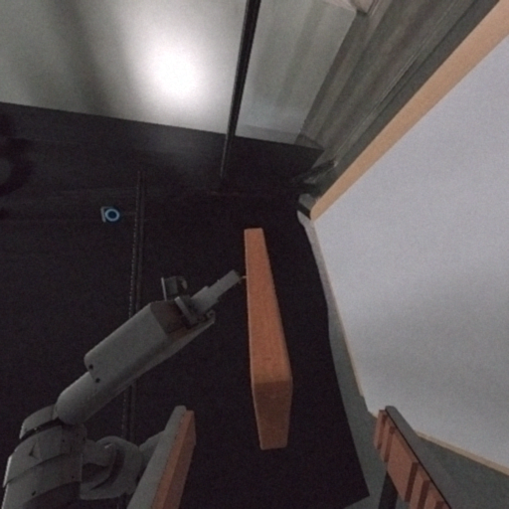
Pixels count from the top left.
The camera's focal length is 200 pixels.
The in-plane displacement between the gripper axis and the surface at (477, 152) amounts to 29.6 centimetres right and 15.9 centimetres up.
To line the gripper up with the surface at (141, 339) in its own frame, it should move 11.9 centimetres left and 4.0 centimetres down.
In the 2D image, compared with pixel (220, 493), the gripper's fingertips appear higher.
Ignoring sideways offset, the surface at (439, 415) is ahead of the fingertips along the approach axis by 21.0 centimetres.
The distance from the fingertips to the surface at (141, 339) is 16.7 centimetres.
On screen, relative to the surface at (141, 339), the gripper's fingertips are lower.
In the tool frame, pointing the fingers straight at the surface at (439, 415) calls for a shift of 29.6 centimetres right and 25.1 centimetres down.
